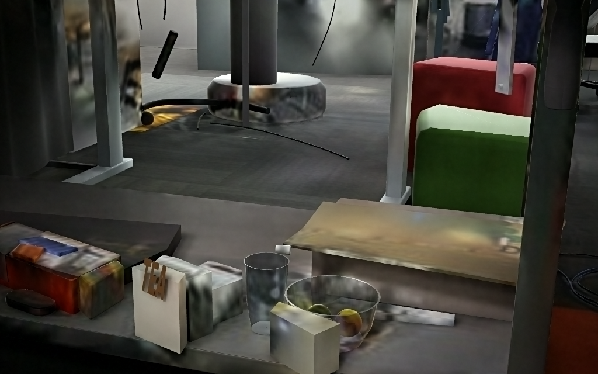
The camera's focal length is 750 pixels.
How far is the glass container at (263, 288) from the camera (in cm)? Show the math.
Real size ≈ 12.3 cm
Endpoints: (259, 333), (267, 252)
Size in the image = √((267 − 259)² + (333 − 252)²) = 81 px
Distance = focal length × real size ÷ size in the image = 750 × 12.3 ÷ 81 = 113.9 cm
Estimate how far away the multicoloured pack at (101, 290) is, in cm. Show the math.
Real size ≈ 7.9 cm
Endpoints: (80, 300), (124, 280)
Size in the image = √((124 − 80)² + (300 − 280)²) = 48 px
Distance = focal length × real size ÷ size in the image = 750 × 7.9 ÷ 48 = 123.4 cm
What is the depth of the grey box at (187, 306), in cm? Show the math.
Real size ≈ 12.1 cm
Endpoints: (187, 261), (187, 343)
Size in the image = 343 − 261 = 82 px
Distance = focal length × real size ÷ size in the image = 750 × 12.1 ÷ 82 = 110.7 cm
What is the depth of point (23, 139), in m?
2.371
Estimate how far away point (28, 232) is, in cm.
135.0
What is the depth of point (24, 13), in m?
2.314
